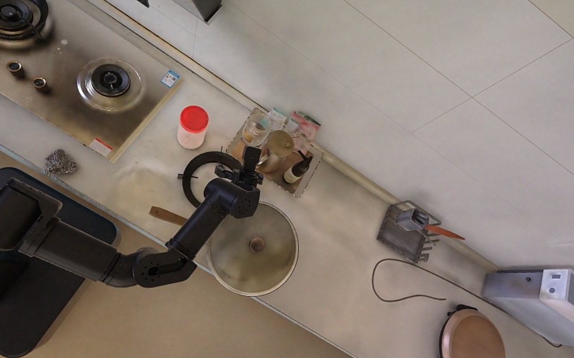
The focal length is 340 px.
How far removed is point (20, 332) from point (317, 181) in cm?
132.6

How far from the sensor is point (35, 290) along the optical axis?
140.9cm

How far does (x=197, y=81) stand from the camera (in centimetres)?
140.7

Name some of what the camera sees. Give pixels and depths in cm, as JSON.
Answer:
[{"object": "water purifier", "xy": [572, 311], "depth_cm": 129.7}, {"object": "black pot support", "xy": [225, 159], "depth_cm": 132.3}, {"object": "clear open jar", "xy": [256, 124], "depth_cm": 140.2}]

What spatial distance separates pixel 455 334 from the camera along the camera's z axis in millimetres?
1384

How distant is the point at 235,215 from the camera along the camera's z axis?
0.88 meters

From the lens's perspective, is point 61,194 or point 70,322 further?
point 70,322

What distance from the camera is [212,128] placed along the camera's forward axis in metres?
1.37

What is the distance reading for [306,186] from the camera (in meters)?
1.39

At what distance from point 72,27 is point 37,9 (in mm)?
128

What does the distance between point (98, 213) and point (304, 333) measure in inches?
53.14

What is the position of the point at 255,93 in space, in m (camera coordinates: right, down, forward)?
(-0.127, -0.343, 1.363)

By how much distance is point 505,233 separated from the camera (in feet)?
4.45

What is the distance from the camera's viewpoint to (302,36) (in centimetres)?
100.4

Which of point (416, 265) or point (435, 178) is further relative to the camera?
point (416, 265)

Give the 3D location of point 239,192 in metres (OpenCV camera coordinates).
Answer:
(-0.122, 0.035, 0.882)

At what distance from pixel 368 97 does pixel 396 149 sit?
0.839 feet

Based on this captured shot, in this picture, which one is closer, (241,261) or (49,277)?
(241,261)
